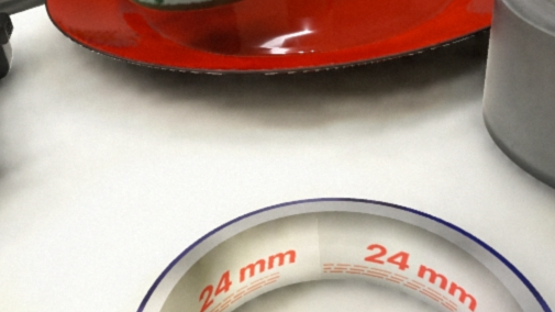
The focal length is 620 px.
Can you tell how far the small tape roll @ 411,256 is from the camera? ~159 millimetres.
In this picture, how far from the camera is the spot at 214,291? ~158 millimetres.
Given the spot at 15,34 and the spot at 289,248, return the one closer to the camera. The spot at 289,248.
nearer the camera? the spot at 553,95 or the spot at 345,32 The spot at 553,95.
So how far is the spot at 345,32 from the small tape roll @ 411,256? ~149 millimetres.
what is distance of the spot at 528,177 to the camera ~201 millimetres.
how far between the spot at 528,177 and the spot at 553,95 ~32 millimetres.
